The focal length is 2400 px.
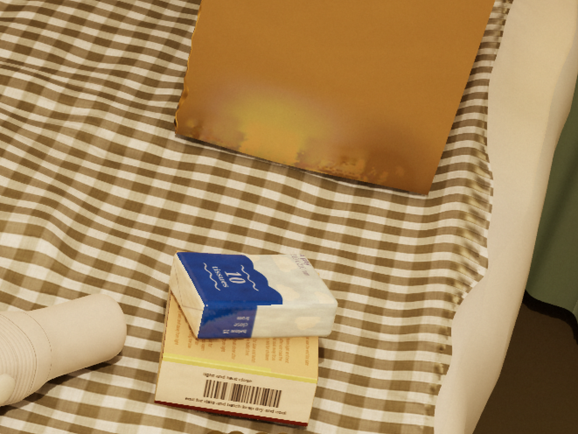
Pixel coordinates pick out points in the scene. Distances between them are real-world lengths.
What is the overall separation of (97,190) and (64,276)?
0.104 m

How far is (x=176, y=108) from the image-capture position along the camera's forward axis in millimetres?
1441

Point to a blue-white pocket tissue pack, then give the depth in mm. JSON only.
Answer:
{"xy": [262, 285], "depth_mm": 1186}

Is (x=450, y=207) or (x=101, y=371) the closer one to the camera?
(x=101, y=371)

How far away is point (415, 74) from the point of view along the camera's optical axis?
1376mm

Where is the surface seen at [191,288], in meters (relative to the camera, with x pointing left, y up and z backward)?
(0.048, -0.035, -1.174)

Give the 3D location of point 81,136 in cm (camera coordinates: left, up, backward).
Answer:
(12.0, 4.6, -138.6)

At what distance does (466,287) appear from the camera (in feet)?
4.337

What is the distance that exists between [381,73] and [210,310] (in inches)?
10.53

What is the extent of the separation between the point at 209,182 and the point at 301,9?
0.368ft

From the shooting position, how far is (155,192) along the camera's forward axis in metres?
1.354

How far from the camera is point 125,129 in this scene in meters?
1.404

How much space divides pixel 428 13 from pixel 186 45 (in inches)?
8.66

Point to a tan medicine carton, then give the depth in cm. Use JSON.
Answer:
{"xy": [256, 389], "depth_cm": 116.1}

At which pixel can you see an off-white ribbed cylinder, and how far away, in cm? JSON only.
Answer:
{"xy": [55, 346], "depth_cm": 113.8}

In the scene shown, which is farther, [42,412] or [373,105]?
[373,105]

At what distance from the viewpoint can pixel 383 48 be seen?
1369 mm

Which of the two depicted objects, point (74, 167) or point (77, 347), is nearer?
point (77, 347)

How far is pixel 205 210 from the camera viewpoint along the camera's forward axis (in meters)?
1.349

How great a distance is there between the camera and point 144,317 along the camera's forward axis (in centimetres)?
123.3
